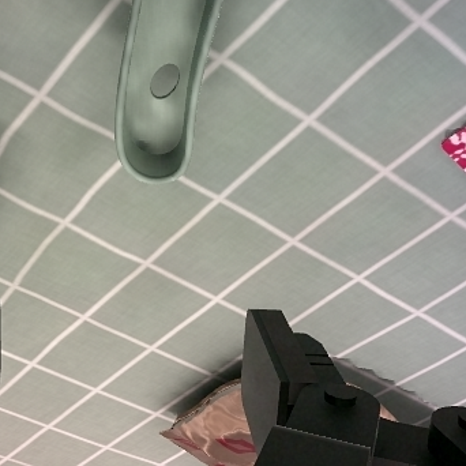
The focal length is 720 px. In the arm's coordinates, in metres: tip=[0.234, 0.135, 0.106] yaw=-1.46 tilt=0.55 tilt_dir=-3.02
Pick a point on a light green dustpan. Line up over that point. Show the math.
Light green dustpan: at (184, 30)
Going straight down, the gripper lands at: (131, 128)
Error right in the image: about 0.014 m
Error up in the image: about 0.030 m
Image right, in the arm's axes = (cos(yaw), sin(yaw)) = (cos(-1.46), sin(-1.46)) = (0.111, -0.994)
Image up, in the arm's axes = (-sin(yaw), cos(yaw)) = (0.994, 0.111)
Move = error right * image right + error up * image up = 0.014 * (0.111, -0.994) + 0.030 * (0.994, 0.111) = (0.031, -0.011) m
Goal = tip + move = (0.234, 0.135) + (0.031, -0.011) = (0.265, 0.124) m
Distance to move = sqrt(0.031^2 + (-0.011)^2) = 0.033 m
Already lined up (within 0.02 m)? 0.033 >= 0.02, so no
